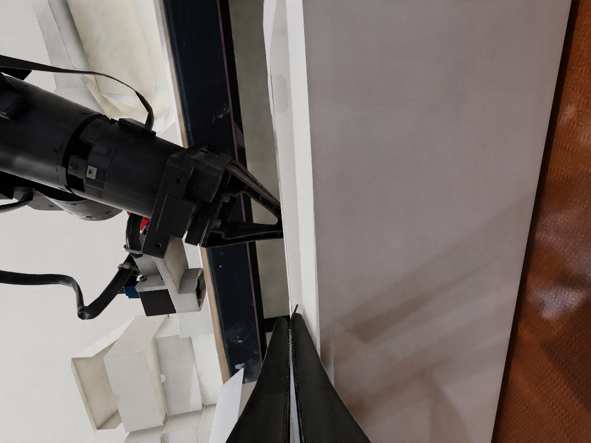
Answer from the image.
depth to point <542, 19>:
3 inches
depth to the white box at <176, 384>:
18 inches
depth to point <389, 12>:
2 inches
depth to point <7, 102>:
5 inches
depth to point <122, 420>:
17 inches
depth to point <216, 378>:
19 inches
